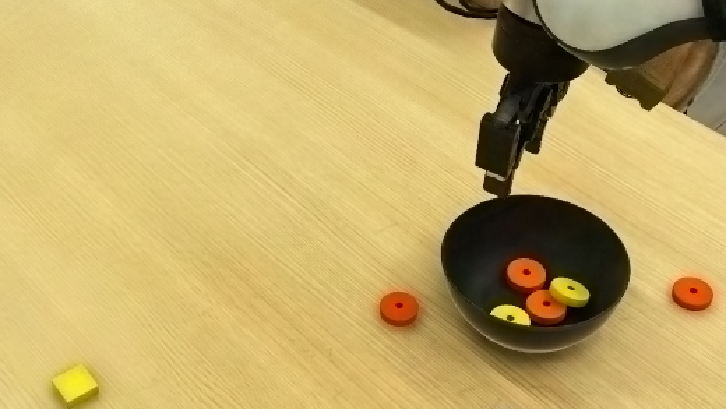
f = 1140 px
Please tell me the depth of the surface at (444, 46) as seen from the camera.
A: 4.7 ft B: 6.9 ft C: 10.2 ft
A: 4.7 ft

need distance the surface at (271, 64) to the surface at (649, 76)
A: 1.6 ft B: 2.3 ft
B: 2.3 ft

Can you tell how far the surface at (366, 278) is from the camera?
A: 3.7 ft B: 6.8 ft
A: 3.7 ft

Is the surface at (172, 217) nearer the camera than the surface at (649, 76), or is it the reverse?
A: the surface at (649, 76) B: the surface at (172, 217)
A: the surface at (649, 76)

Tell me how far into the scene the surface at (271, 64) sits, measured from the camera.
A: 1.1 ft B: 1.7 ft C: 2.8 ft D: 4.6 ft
D: 4.6 ft

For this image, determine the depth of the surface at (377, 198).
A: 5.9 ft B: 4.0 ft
B: 4.0 ft

